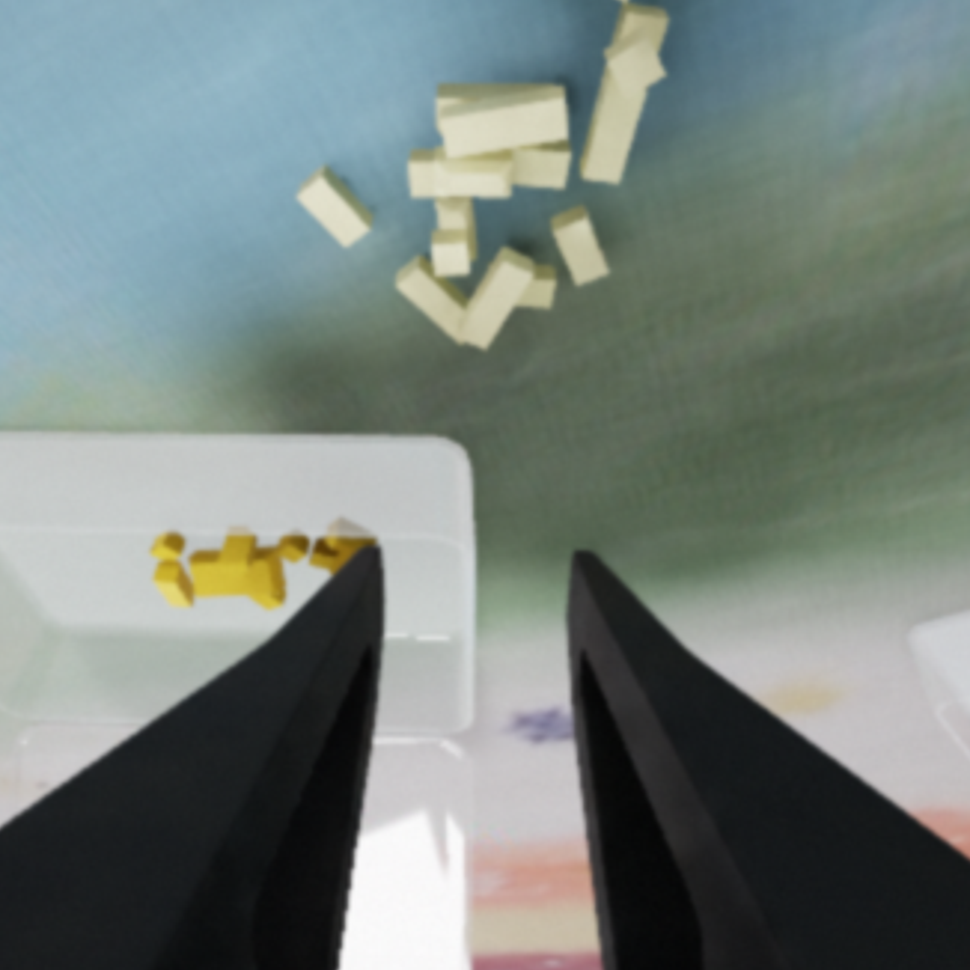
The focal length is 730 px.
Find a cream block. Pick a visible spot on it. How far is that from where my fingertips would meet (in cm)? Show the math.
Where the fingertips would meet: at (476, 579), depth ~ 11.5 cm
Cream block: at (545, 111), depth ~ 7.0 cm
Ahead = object depth - fingertip depth = 7.0 - 11.5 = -4.5 cm
Right of the fingertips ~ 0.4 cm
Down from the fingertips ~ -5.4 cm
Straight-line distance = sqrt(ahead**2 + right**2 + down**2) = sqrt((-4.5)**2 + 0.4**2 + (-5.4)**2) = 7.0 cm
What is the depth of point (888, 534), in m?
0.13
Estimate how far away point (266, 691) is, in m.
0.07
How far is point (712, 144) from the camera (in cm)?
8.0
